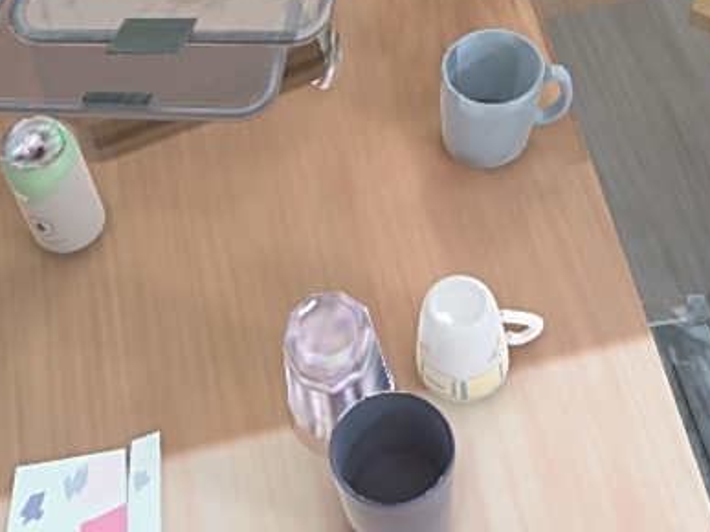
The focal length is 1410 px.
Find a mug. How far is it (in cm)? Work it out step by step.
Position in the image: (472, 76)
Edges: (445, 142), (538, 49)
Apparent size = sqrt((538 - 445)^2 + (142 - 49)^2) = 132 px
Real size: about 11.6 cm
Depth = focal length * real size / apparent size = 1410 * 11.6 / 132 = 123.9 cm
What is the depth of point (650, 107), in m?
2.40
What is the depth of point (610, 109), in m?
2.41
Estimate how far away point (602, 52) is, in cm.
248.8
